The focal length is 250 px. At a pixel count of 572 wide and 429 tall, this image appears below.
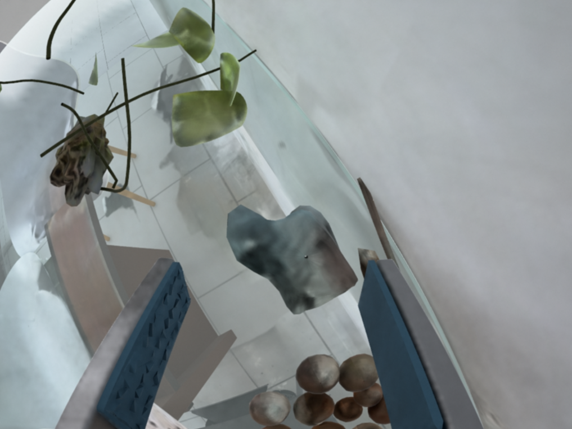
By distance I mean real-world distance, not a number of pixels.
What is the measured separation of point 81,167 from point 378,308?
16.9cm

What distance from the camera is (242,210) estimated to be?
0.131 meters

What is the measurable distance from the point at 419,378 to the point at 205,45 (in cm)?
18.0

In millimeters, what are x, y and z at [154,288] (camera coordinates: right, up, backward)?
(-37, -21, -61)

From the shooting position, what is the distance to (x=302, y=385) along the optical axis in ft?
0.347

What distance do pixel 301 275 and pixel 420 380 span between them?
0.088 metres

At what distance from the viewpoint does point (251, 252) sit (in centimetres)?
12.6

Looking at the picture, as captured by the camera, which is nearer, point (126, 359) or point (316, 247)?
point (126, 359)

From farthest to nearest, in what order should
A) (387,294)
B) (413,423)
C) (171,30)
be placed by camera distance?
(171,30) > (387,294) > (413,423)

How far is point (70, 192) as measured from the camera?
0.121 metres

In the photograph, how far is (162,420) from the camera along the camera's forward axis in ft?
0.373

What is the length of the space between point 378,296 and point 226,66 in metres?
0.150

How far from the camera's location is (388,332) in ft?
0.178

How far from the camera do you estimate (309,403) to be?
0.338 ft

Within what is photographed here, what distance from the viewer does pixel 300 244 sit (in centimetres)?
12.5

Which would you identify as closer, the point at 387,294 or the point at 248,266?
the point at 387,294

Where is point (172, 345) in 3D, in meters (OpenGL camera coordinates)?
(-0.034, -0.039, -0.062)
